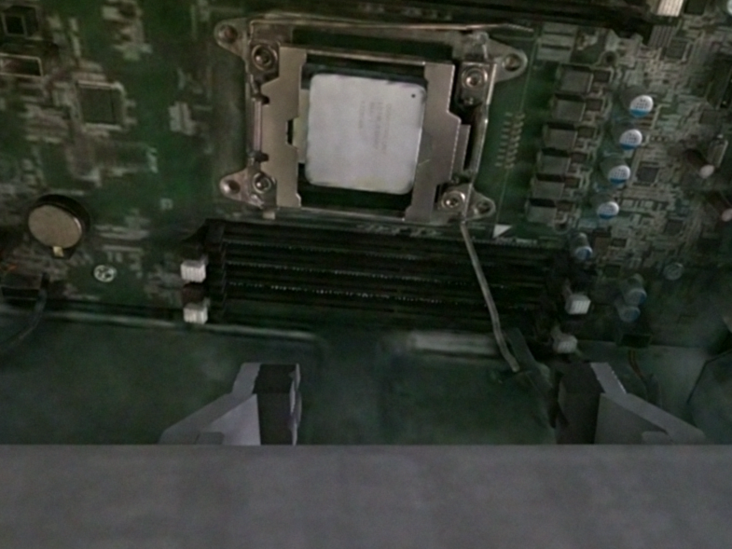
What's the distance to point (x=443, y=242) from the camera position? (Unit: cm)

The camera is 26.9 cm from point (x=443, y=242).

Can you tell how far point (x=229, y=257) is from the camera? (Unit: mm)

Around 273 mm.

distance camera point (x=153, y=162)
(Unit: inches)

Around 10.0 in.

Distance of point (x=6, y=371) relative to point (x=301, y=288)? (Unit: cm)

My estimate is 11.2 cm.

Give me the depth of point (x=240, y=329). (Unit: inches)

Maybe 11.3 in.

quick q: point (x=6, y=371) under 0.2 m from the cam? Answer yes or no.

no

